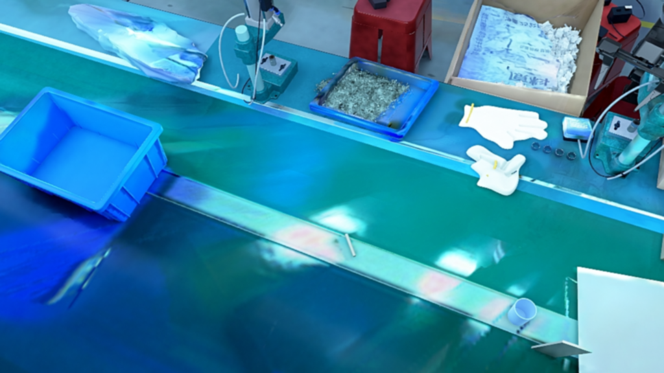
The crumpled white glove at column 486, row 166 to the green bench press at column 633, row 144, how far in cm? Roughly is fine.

My estimate is 35 cm.

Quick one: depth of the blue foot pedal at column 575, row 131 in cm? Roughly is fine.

The blue foot pedal at column 575, row 131 sits about 129 cm away.

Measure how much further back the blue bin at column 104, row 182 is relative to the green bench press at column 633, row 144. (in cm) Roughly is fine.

The gap is 20 cm.

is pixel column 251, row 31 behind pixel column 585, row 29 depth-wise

no

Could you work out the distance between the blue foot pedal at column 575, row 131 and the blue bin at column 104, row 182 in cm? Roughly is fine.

Looks like 136 cm.

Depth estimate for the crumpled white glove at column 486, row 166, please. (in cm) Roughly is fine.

It's 127 cm away.

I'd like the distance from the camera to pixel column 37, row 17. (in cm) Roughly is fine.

I'd estimate 177 cm.

